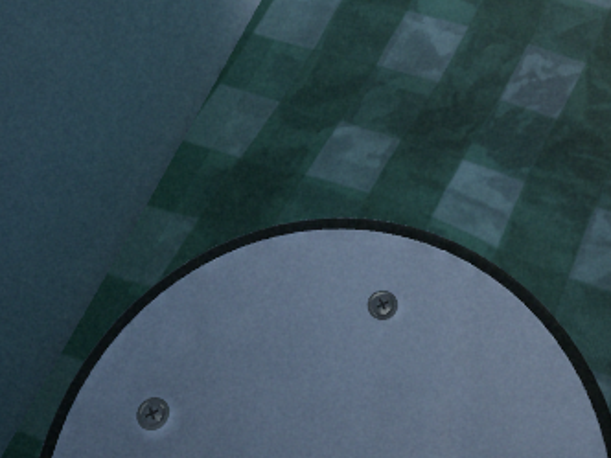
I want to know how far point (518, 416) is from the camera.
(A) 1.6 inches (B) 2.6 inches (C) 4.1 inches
B
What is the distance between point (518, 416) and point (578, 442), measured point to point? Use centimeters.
0.7 centimeters
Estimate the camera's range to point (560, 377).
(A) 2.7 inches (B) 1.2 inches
A
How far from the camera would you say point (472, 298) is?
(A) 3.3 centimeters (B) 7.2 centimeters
B
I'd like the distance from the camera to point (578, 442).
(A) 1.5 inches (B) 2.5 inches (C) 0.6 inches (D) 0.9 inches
B
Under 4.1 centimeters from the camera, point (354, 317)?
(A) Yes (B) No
B
